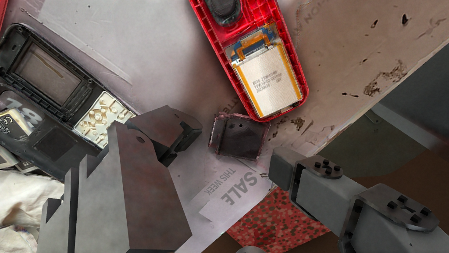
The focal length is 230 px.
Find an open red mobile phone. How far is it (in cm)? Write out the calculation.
Pixel: (248, 30)
Opposite edges: (221, 64), (288, 31)
Span in pixels = sqrt((288 - 221)^2 + (64 - 31)^2) = 75 px
True span ≈ 4.7 cm
Depth = focal length * true span / span in pixels = 230 * 4.7 / 75 = 14.4 cm
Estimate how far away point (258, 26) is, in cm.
14.8
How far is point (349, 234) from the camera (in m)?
0.132
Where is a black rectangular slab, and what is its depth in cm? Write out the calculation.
Pixel: (246, 136)
Opposite edges: (211, 130), (264, 141)
Span in pixels = sqrt((264 - 211)^2 + (141 - 130)^2) = 54 px
True span ≈ 4.4 cm
Depth = focal length * true span / span in pixels = 230 * 4.4 / 54 = 18.7 cm
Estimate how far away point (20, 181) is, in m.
0.198
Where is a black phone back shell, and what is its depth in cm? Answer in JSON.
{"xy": [49, 138], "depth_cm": 18.5}
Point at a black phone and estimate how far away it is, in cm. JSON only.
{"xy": [77, 104], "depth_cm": 17.6}
